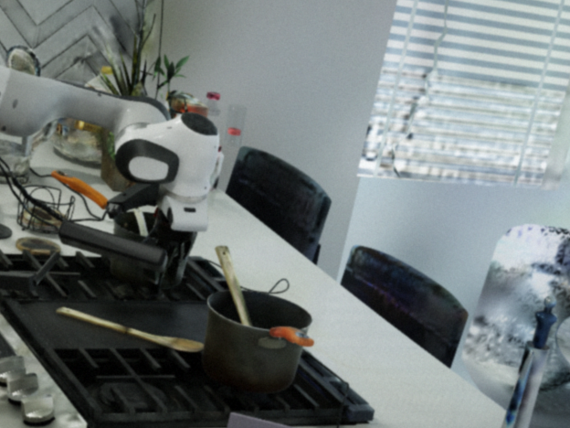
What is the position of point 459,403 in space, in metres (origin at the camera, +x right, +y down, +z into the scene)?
(0.336, 0.364, 3.064)

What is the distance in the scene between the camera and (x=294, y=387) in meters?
2.885

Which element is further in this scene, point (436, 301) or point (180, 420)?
point (436, 301)

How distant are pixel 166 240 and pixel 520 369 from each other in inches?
26.14

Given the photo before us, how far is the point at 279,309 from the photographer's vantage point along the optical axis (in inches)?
115.56

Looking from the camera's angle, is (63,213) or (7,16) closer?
(63,213)

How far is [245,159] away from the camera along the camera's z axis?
449.6 centimetres

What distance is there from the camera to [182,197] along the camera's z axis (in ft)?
9.162

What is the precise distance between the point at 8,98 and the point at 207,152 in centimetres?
35.2

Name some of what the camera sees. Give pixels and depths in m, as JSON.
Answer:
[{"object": "large grey pot", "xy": [266, 369], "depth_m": 2.794}, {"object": "potted plant", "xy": [133, 89], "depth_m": 3.866}, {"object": "wooden spoon", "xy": [186, 346], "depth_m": 2.962}, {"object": "stovetop grate", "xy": [213, 415], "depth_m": 2.724}]

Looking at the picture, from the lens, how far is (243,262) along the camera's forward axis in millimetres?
3612

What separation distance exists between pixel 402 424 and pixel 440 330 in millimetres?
702

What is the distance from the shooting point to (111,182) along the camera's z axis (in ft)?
12.927

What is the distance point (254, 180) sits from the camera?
14.612 feet

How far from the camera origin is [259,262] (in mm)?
3644

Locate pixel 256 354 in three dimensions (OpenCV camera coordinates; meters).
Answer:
(-0.050, 0.245, 2.780)

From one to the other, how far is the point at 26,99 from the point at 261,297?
1.926ft

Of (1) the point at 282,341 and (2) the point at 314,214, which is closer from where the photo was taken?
(1) the point at 282,341
